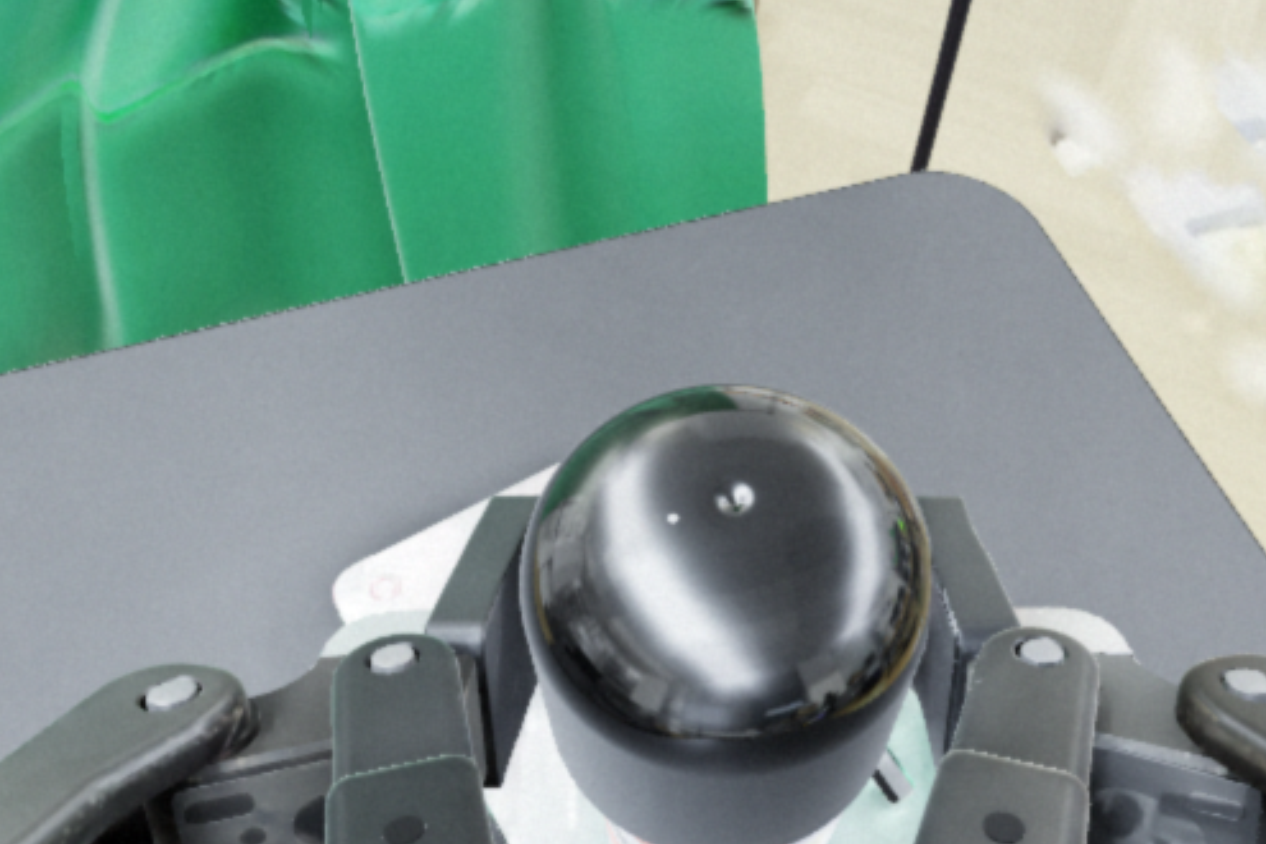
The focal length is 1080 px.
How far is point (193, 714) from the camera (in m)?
0.098
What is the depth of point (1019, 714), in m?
0.098
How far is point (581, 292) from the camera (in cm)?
45.9
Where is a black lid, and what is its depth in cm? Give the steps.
Location: (696, 548)
Endpoints: (521, 620), (928, 620)
Size in pixels = 928 - 521 = 407 px
True size ~ 4.7 cm
Depth = focal length * true size / size in pixels = 1080 * 4.7 / 407 = 12.5 cm
